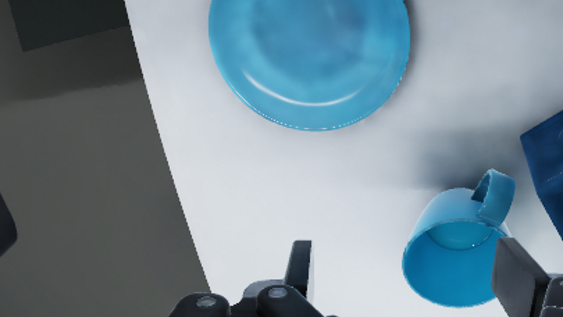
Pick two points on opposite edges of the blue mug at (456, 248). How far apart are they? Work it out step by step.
Real size ≈ 6.3 cm
Edge pixels: (442, 305), (471, 189)
Size in pixels = √((471 − 442)² + (305 − 189)²) = 120 px
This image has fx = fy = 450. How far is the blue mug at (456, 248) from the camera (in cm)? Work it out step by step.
Distance from the camera = focal length × real size / size in pixels = 450 × 6.3 / 120 = 23.6 cm
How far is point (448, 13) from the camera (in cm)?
18.7
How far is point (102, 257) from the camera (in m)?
1.604
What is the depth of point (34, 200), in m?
1.549
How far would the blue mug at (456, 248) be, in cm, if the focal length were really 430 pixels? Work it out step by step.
Distance from the camera = focal length × real size / size in pixels = 430 × 6.3 / 120 = 22.6 cm
